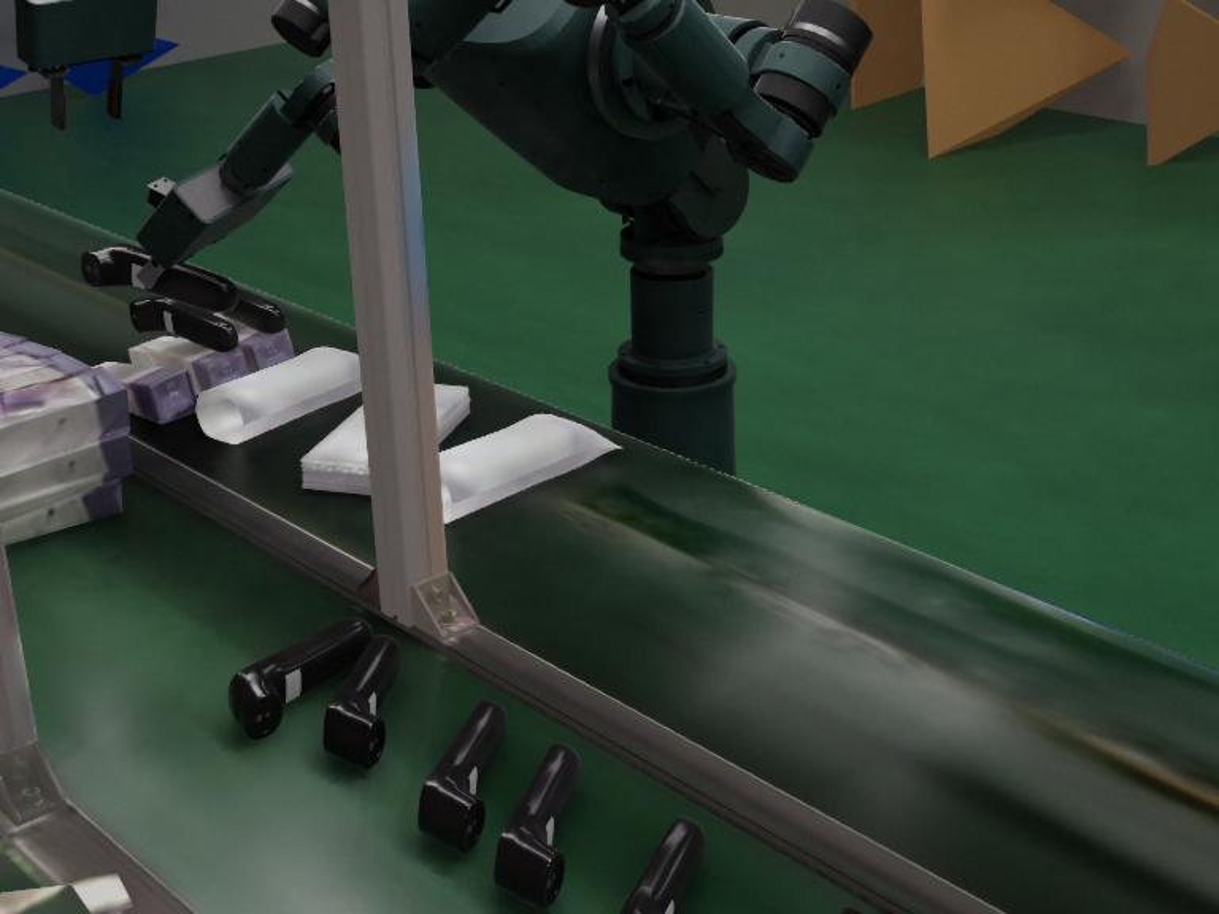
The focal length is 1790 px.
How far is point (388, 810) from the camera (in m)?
1.210
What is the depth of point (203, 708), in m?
1.339
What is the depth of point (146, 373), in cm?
189.8
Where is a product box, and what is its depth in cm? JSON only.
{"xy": [64, 419], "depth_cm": 157.9}
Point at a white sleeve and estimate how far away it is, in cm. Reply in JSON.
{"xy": [276, 386], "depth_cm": 182.6}
